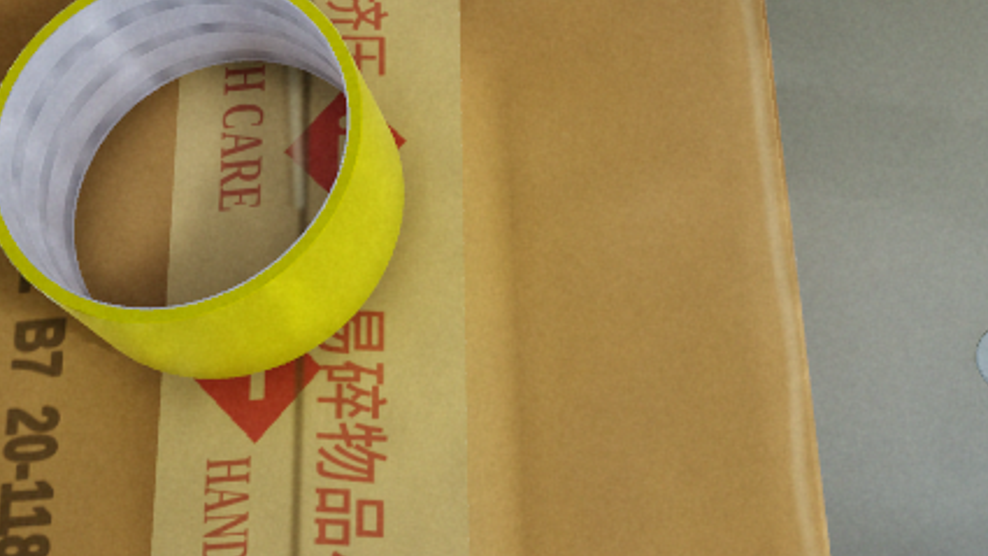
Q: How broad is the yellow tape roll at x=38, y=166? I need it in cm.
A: 9.5 cm.
